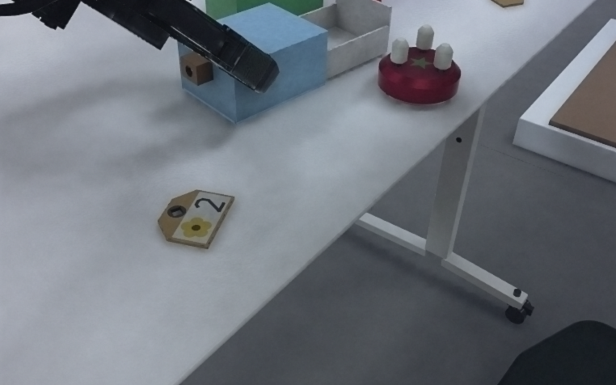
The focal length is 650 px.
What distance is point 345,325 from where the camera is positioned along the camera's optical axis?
1.377m

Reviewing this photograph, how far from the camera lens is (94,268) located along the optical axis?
40.9 cm

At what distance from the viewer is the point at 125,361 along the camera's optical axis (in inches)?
14.00

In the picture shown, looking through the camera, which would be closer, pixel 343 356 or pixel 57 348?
pixel 57 348

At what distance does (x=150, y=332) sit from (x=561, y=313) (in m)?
1.242

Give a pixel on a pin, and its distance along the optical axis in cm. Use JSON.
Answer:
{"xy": [398, 51], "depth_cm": 55.9}

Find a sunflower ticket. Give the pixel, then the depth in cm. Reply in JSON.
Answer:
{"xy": [196, 216], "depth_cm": 44.5}

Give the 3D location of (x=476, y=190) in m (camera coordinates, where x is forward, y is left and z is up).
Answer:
(1.749, -0.456, 0.005)

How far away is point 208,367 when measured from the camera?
4.222 ft

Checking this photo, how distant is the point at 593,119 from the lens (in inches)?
72.10

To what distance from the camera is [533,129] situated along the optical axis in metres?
1.858

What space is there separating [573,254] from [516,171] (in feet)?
1.108

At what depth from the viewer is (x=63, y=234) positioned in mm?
432

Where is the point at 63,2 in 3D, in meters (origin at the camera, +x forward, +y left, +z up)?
(0.404, 0.153, 0.118)

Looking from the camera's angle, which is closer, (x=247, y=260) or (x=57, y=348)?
(x=57, y=348)

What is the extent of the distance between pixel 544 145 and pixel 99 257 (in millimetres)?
1667

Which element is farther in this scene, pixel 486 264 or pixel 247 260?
pixel 486 264

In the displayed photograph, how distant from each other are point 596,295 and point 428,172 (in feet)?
1.806

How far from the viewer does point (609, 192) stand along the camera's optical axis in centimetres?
175.3
